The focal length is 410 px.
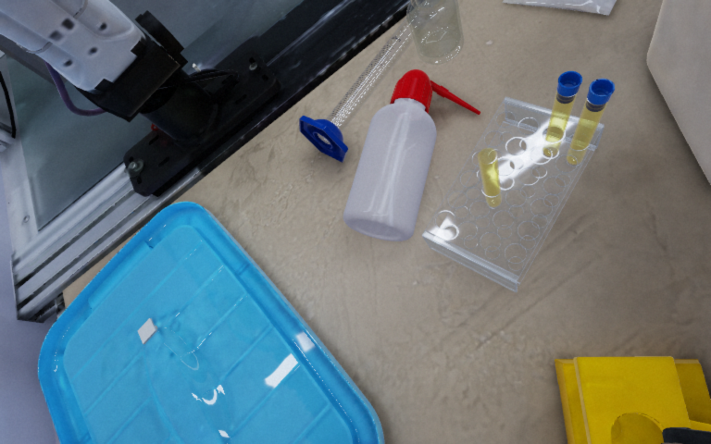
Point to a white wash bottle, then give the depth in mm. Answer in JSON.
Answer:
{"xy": [393, 179], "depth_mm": 304}

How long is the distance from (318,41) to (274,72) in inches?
2.42

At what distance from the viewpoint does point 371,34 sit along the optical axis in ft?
1.433

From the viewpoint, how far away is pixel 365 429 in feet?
0.970

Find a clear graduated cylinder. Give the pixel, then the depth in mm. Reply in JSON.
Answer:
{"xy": [330, 139], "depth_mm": 370}

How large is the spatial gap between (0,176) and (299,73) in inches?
19.48

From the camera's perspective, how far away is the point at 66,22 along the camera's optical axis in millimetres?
250

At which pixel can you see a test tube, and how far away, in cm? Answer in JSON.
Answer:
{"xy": [558, 127], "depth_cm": 28.0}

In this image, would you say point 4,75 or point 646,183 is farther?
point 4,75

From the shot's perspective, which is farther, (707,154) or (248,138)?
(248,138)

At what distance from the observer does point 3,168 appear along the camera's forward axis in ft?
1.939

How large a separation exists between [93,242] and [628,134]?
0.544 metres

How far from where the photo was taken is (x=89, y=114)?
16.82 inches

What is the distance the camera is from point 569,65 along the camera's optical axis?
346 millimetres

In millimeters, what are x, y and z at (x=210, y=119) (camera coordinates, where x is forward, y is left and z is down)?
(432, 154, -109)

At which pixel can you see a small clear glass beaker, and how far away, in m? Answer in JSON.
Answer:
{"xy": [426, 31], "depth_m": 0.357}

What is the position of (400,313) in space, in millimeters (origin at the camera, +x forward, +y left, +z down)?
(321, -36, 72)

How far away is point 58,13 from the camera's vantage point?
0.242m

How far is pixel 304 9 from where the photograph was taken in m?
0.481

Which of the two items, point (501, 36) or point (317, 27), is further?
point (317, 27)

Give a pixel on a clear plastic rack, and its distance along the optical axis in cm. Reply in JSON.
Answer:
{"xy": [471, 201], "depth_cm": 29.9}

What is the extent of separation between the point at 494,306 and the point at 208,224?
0.289 meters
